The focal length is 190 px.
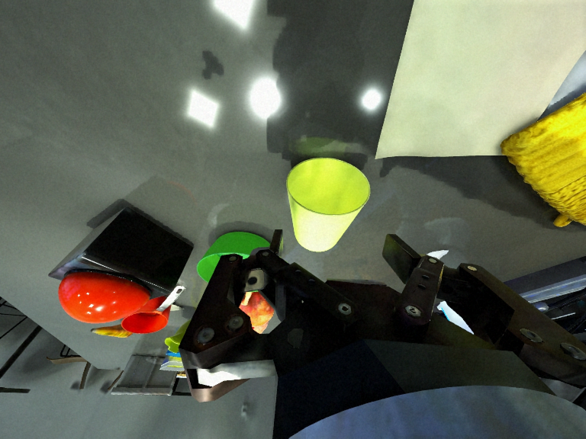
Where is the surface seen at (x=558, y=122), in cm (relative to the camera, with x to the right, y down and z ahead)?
(21.1, -7.7, 15.0)

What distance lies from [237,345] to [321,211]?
0.655 feet

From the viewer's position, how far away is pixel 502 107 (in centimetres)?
15.7

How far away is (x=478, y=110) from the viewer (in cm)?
16.0

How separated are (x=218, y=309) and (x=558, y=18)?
261 mm

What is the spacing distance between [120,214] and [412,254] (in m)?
0.32

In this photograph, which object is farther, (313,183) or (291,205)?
(313,183)

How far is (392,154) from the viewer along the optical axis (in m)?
0.19

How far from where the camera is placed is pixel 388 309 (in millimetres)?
80

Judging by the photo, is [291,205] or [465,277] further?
[291,205]

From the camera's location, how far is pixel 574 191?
7.88 inches

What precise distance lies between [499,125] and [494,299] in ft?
0.55

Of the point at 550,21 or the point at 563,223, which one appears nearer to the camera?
the point at 550,21

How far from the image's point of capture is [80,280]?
0.20 metres

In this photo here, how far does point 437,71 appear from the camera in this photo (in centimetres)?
14.3

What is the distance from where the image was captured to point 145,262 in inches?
9.50

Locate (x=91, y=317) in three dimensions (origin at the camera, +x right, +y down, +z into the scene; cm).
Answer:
(-22.2, 10.8, 20.8)
